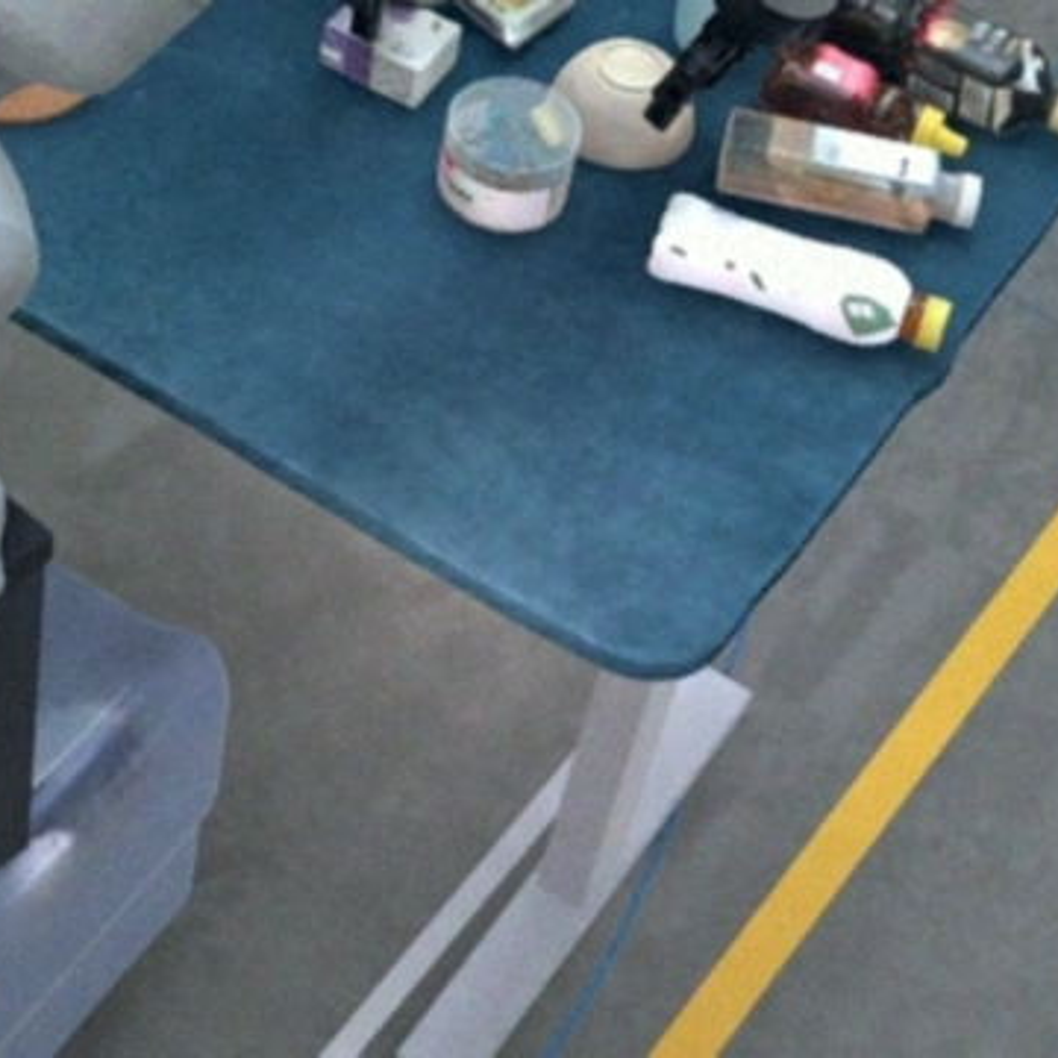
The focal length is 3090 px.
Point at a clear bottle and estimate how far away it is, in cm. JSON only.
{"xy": [841, 160], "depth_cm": 234.5}
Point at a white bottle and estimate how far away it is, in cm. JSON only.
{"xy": [753, 251], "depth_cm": 226.3}
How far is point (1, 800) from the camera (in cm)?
228.2
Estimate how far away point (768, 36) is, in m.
2.224
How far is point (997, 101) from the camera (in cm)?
243.0
